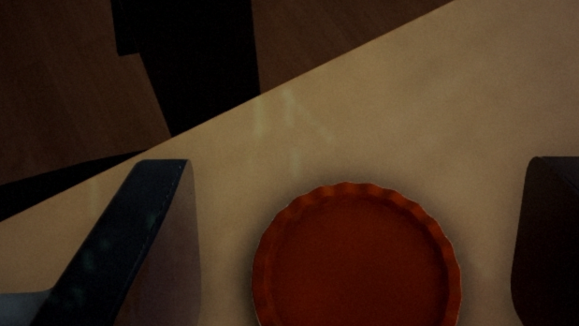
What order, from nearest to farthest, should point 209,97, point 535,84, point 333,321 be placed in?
1. point 333,321
2. point 535,84
3. point 209,97

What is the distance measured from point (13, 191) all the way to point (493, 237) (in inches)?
30.35

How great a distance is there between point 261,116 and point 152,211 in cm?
5.8

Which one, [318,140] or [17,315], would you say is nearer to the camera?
[17,315]

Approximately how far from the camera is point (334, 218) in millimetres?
103

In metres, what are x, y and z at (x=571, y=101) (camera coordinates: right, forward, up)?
(0.054, 0.118, 0.012)

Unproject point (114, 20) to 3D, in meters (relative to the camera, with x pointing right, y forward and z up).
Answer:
(-0.170, 0.603, 0.139)

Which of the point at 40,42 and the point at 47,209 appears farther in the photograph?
the point at 40,42

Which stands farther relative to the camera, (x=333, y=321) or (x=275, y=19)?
(x=275, y=19)

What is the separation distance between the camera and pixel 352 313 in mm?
96

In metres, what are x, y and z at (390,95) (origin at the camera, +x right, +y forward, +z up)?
(0.019, 0.119, 0.013)

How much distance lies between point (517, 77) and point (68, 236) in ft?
0.291

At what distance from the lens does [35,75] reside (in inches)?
39.79

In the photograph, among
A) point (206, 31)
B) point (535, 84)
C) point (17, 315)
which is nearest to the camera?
point (17, 315)

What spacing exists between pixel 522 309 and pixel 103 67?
1.010 meters

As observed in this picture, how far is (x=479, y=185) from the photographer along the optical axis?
111mm

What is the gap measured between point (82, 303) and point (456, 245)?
0.074 meters

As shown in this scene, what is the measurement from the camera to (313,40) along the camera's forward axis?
1.038 metres

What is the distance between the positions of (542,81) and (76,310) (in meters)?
0.103

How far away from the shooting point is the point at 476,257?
105 millimetres

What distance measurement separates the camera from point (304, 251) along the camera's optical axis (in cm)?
10.1

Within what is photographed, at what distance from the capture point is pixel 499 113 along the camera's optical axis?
0.384 ft

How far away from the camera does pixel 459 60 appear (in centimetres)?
12.3
